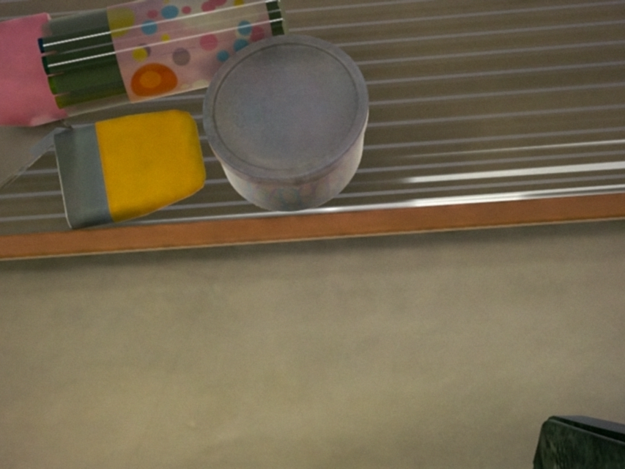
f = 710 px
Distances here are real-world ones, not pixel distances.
distance from the spot at x=9, y=36 to the spot at x=257, y=336 is roughly 6 in
Measured from the camera, the spot at x=189, y=162 is 11 in away.
Measured from the camera, the spot at x=310, y=347 is 11 in away.
